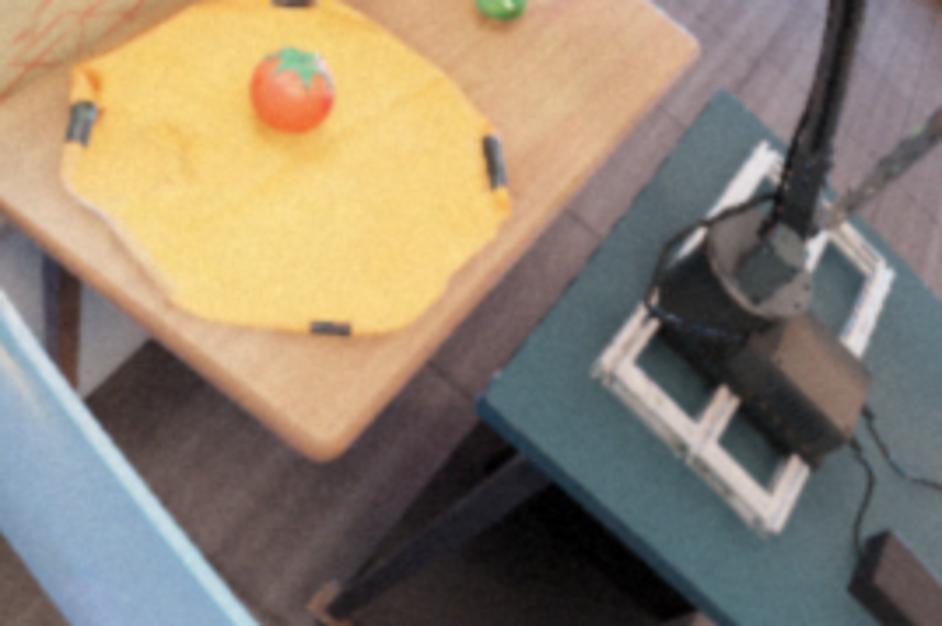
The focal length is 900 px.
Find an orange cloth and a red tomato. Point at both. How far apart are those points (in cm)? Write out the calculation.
Orange cloth: at (225, 225), depth ~ 57.3 cm
Red tomato: at (306, 89), depth ~ 57.5 cm
Difference across the image ~ 10.8 cm
Depth difference = 57.5 - 57.3 = 0.2 cm
Straight-line distance = sqrt(difference across the image**2 + depth difference**2) = sqrt(10.8**2 + 0.2**2) = 10.8 cm
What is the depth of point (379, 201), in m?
0.617
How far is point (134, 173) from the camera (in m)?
0.570
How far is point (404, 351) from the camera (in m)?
0.578
